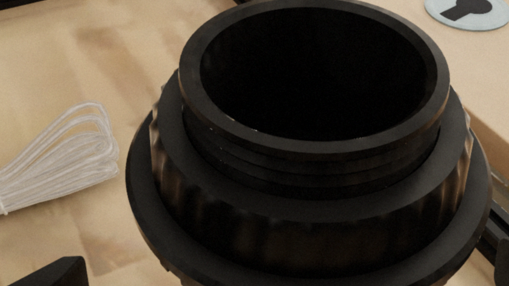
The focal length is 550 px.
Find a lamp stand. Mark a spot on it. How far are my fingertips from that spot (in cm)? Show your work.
Where the fingertips would meet: pixel (294, 273), depth ~ 10.9 cm
Lamp stand: pixel (292, 140), depth ~ 6.2 cm
Ahead = object depth - fingertip depth = 6.2 - 10.9 = -4.7 cm
Right of the fingertips ~ -0.3 cm
Down from the fingertips ~ -2.2 cm
Total distance = sqrt(ahead**2 + right**2 + down**2) = sqrt((-4.7)**2 + (-0.3)**2 + (-2.2)**2) = 5.2 cm
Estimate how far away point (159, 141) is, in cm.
7.3
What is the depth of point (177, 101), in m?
0.078
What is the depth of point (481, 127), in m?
0.393
